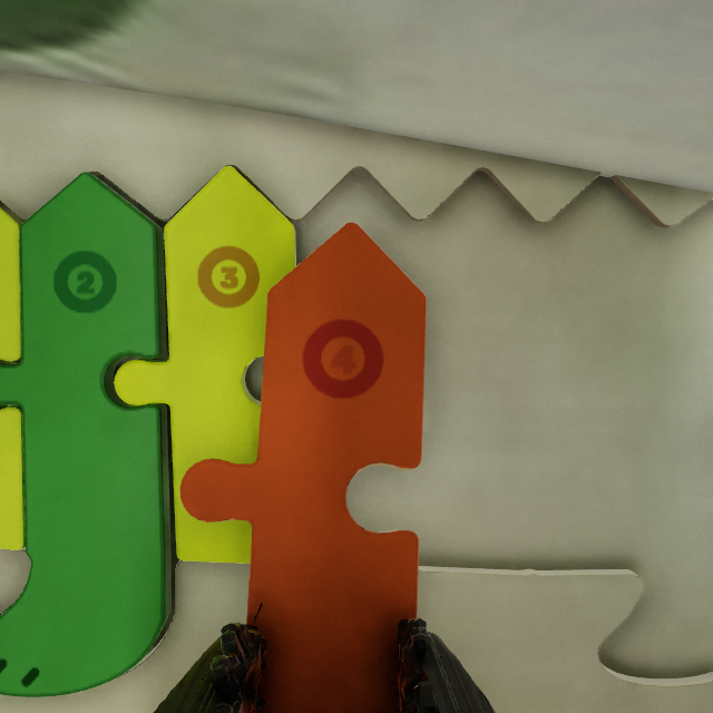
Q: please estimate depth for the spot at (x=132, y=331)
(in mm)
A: 132 mm
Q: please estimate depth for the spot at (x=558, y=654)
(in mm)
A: 140 mm
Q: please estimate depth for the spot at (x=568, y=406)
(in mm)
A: 142 mm
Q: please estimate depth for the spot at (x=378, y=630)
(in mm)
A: 95 mm
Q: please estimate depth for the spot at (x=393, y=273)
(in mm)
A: 105 mm
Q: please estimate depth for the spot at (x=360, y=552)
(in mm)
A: 97 mm
